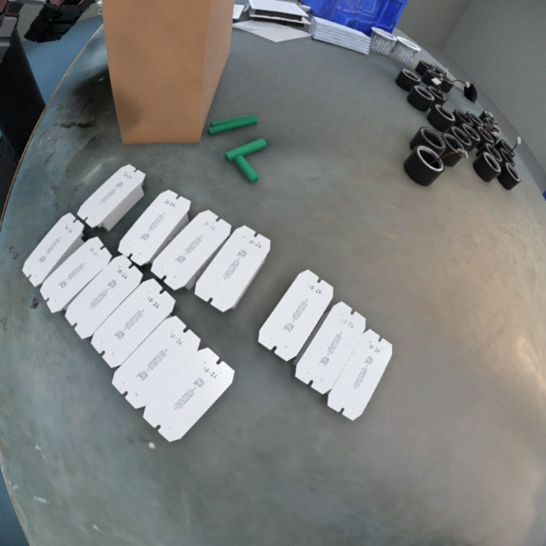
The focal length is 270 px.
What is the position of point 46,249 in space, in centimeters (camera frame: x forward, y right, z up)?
(21.9, -23.9, 2.5)

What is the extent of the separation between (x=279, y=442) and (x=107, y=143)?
42.3 centimetres

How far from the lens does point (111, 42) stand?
0.175 metres

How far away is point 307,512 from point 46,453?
270 mm

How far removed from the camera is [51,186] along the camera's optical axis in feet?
0.885

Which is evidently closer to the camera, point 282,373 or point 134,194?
point 282,373

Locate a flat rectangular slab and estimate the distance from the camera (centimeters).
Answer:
(269, 19), 55.0 centimeters

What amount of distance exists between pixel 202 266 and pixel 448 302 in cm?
30.6

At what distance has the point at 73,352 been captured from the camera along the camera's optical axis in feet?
0.698

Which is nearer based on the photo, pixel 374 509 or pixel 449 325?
pixel 374 509

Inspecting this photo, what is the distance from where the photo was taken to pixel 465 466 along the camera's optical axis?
229 mm

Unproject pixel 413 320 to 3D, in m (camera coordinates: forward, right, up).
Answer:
(0.290, 0.164, -0.056)

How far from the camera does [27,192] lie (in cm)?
26.0

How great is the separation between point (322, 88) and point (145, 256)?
44.8cm

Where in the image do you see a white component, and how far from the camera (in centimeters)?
[110, 200], 25.2 centimeters

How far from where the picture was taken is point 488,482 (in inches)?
8.72

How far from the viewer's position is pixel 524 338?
317 mm

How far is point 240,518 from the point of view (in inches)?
7.23

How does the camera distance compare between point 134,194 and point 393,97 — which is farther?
point 393,97

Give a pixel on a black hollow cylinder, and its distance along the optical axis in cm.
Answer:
(487, 168), 41.6 cm
